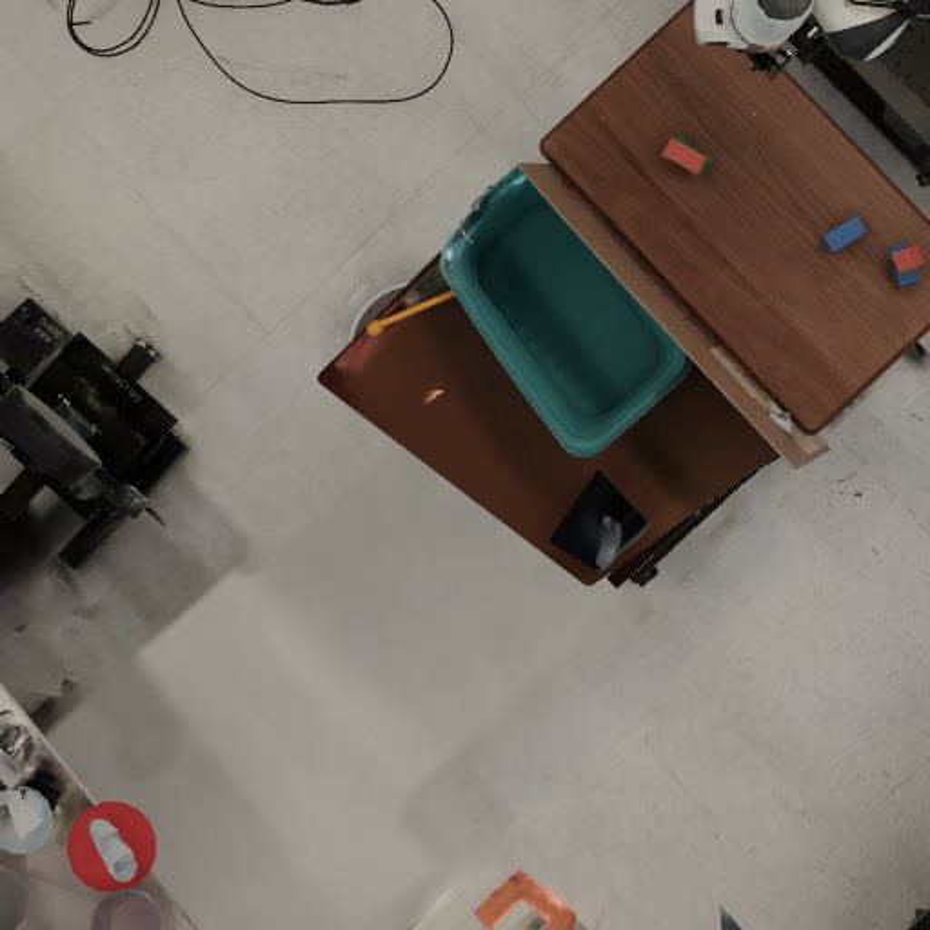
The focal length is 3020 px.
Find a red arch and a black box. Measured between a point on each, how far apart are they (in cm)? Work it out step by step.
Red arch: at (691, 157), depth ≈ 444.1 cm
Black box: at (594, 516), depth ≈ 447.8 cm
Gap in the image plane ≈ 54.8 cm
Depth gap = 447.8 - 444.1 = 3.7 cm
Straight-line distance = √(gap in the image plane² + depth gap²) = √(54.8² + 3.7²) = 54.9 cm
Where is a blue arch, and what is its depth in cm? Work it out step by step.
Position in the image: (843, 235)
Edge pixels: (826, 246), (862, 224)
Apparent size = √((862 - 826)² + (246 - 224)²) = 42 px
Physical size ≈ 6.1 cm
Depth = focal length · physical size / apparent size = 3020 · 6.1 / 42 = 438.6 cm
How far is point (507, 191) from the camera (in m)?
4.529
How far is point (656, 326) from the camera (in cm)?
457.2
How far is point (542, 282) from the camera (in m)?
4.647
